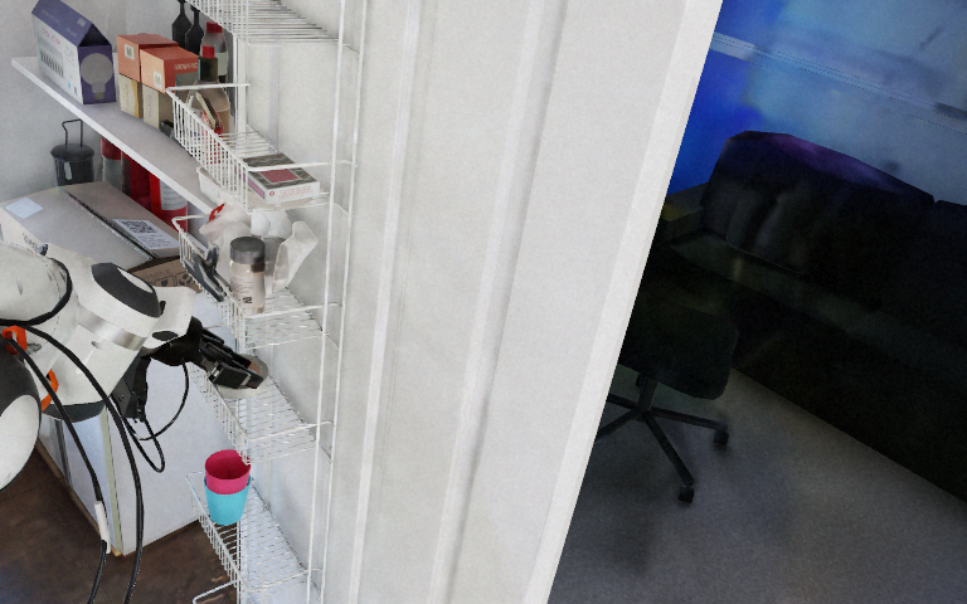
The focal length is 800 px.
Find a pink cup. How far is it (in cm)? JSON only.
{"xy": [224, 472], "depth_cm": 140.5}
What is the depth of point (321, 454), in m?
1.213
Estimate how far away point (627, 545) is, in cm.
255.7
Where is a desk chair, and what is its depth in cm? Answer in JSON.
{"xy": [651, 342], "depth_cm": 269.8}
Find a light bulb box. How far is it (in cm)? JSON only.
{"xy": [86, 61], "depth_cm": 175.6}
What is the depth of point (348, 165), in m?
0.938
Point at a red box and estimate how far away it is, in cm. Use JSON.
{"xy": [149, 40], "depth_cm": 172.5}
